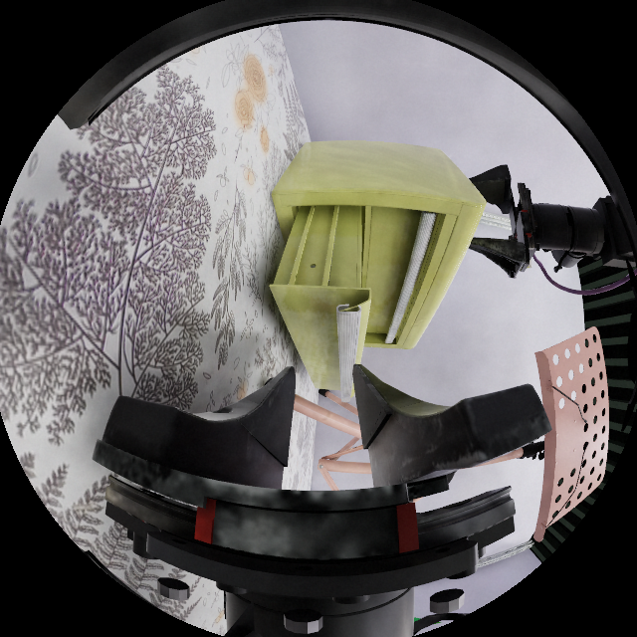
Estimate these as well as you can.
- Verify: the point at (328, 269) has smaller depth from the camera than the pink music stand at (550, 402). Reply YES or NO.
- YES
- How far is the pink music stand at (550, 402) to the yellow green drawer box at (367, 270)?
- 378 millimetres
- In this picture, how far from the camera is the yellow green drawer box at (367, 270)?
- 253 millimetres
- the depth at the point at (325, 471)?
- 296 millimetres
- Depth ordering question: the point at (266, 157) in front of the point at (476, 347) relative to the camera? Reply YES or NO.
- YES
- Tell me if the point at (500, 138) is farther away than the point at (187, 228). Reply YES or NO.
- YES
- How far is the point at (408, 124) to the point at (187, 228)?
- 441 millimetres
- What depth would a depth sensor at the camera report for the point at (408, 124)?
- 292 millimetres
